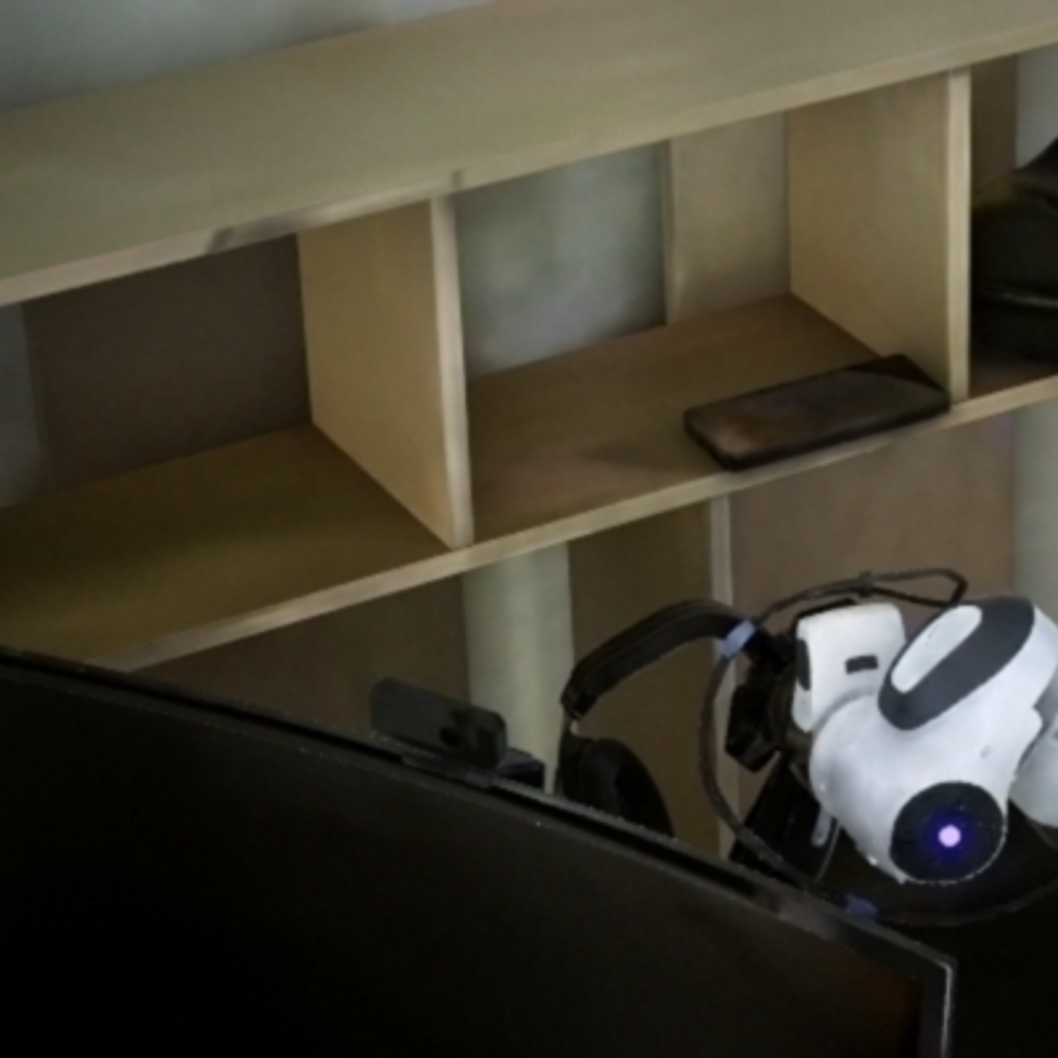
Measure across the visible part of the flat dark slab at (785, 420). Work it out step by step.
Physical size ~ 18.5 cm
Endpoints: (698, 444), (936, 380)
Apparent size = sqrt((936 - 698)**2 + (444 - 380)**2) = 246 px
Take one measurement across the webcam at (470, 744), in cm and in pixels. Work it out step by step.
Physical size ~ 11.3 cm
Endpoints: (367, 710), (544, 769)
Apparent size = sqrt((544 - 367)**2 + (769 - 710)**2) = 187 px
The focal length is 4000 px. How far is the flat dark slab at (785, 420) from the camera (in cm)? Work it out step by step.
Depth = focal length * physical size / apparent size = 4000 * 18.5 / 246 = 300.8 cm
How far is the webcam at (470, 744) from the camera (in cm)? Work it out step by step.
Depth = focal length * physical size / apparent size = 4000 * 11.3 / 187 = 241.7 cm
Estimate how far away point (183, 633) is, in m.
2.60
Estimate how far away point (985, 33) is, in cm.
274.9
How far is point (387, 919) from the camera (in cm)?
240.7
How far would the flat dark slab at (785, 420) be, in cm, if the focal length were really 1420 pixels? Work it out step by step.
Depth = focal length * physical size / apparent size = 1420 * 18.5 / 246 = 106.8 cm
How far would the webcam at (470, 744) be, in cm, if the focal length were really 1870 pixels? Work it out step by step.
Depth = focal length * physical size / apparent size = 1870 * 11.3 / 187 = 113.0 cm
